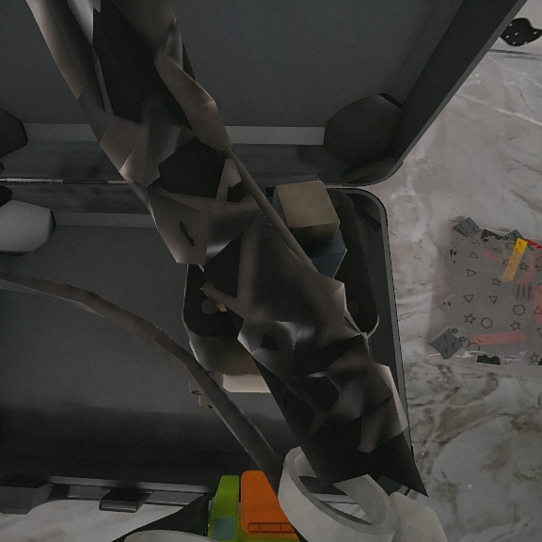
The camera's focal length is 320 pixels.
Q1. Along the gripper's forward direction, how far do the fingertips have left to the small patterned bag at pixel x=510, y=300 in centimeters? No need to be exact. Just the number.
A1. 10

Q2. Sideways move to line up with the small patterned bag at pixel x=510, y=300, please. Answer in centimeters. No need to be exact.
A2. right by 21

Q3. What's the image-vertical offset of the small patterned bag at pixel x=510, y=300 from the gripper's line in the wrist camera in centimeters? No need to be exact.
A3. up by 9

